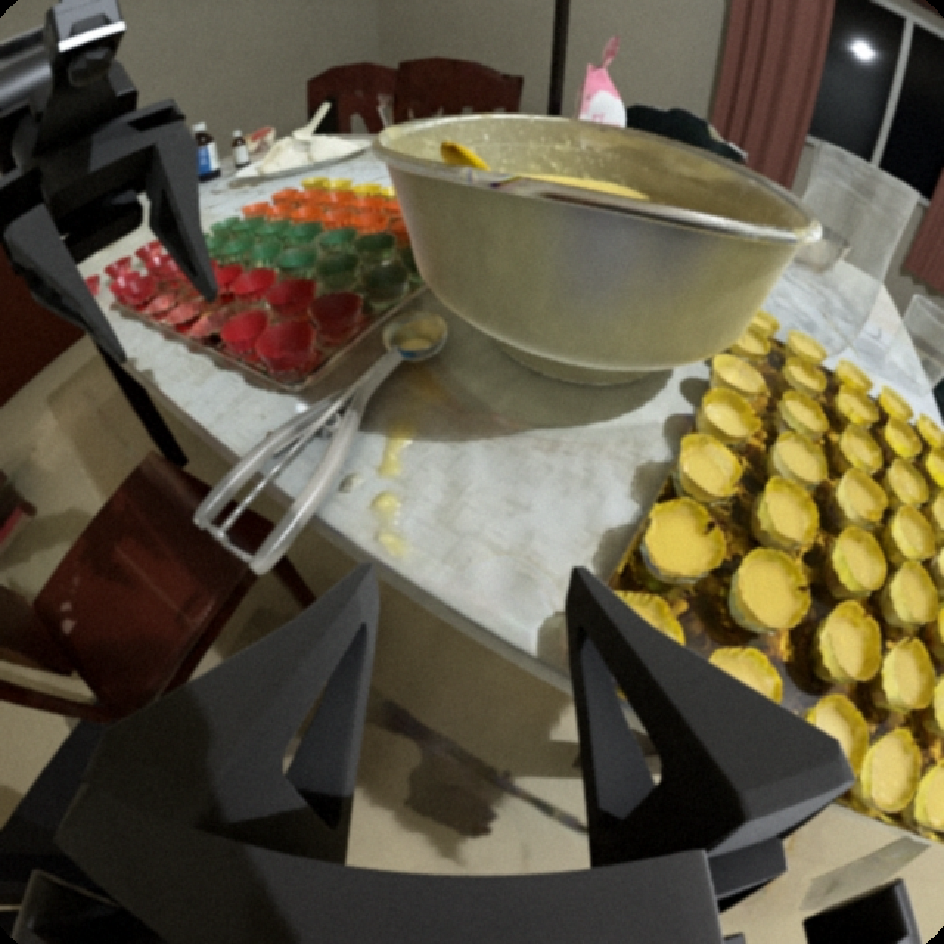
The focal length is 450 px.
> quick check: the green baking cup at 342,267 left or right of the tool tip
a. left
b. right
a
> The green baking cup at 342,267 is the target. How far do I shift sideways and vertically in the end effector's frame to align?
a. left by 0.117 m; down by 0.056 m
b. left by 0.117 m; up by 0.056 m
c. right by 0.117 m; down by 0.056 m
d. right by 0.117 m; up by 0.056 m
b
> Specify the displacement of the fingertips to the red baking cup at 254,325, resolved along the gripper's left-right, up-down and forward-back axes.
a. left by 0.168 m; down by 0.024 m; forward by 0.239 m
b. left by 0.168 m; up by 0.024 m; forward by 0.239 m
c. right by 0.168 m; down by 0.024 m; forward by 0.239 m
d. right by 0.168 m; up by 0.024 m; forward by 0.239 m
b
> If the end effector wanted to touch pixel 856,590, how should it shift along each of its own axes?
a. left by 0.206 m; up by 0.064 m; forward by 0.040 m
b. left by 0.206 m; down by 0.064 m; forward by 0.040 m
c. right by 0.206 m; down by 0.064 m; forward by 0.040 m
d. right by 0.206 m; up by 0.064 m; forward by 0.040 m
c
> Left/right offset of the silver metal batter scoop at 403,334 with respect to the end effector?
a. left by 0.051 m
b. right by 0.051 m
a
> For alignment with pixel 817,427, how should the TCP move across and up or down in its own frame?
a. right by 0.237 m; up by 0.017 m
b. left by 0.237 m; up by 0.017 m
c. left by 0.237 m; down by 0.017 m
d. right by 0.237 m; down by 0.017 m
d
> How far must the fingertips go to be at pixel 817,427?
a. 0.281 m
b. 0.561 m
a
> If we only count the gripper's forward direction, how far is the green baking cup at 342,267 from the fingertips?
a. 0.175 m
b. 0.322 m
b
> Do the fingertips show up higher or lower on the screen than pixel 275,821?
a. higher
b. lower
a
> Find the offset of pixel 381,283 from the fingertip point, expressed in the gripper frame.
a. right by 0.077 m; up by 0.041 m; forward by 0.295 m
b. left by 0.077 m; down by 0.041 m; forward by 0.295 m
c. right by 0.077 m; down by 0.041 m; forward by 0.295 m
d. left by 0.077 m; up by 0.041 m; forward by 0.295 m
d
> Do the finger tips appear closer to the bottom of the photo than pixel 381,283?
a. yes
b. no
a
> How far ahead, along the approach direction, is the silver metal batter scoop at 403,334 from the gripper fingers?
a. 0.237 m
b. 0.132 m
a
